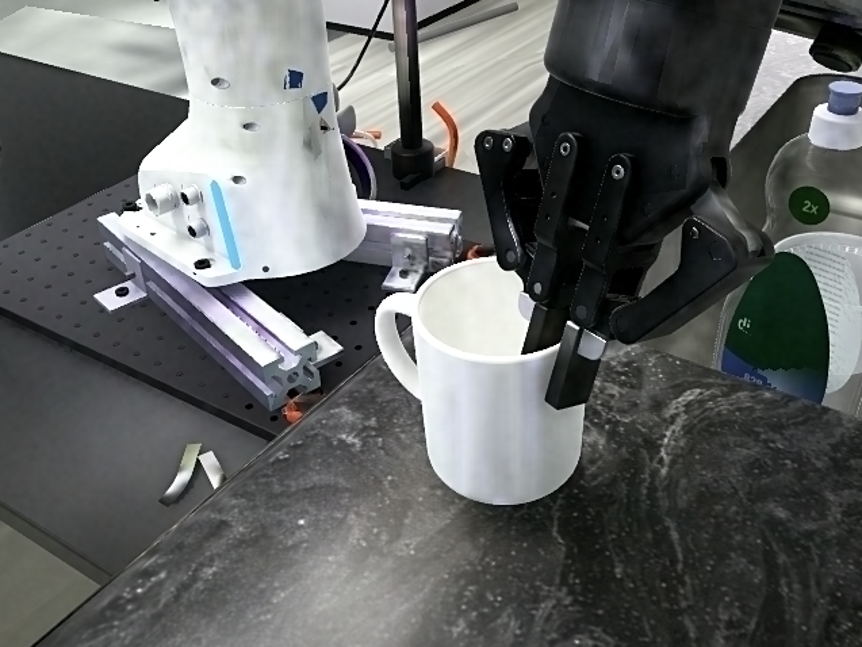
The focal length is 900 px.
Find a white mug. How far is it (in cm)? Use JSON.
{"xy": [495, 431], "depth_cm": 37.4}
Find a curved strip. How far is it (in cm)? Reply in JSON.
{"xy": [177, 483], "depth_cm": 62.0}
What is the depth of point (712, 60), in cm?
29.0
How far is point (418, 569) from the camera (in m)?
0.41
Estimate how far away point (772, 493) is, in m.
0.44
